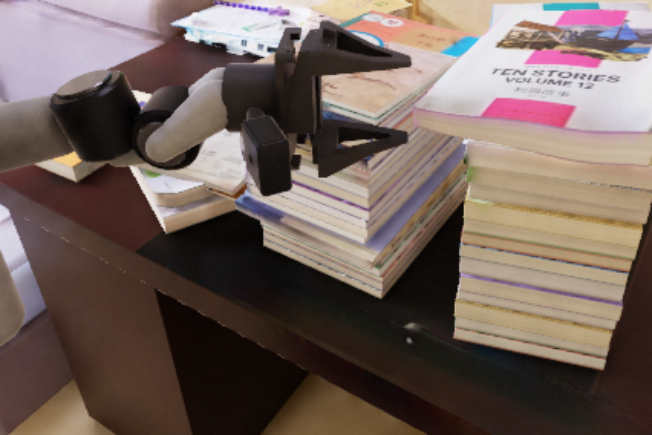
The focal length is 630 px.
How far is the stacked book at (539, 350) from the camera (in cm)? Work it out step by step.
True size ≈ 15.5 cm
Endpoints: (454, 333), (604, 364)
Size in the image = √((604 − 454)² + (364 − 333)²) = 153 px
Depth = focal length × true size ÷ size in the image = 630 × 15.5 ÷ 153 = 63.8 cm
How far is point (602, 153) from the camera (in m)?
0.425
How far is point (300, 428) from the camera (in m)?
1.434
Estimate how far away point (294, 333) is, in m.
0.709
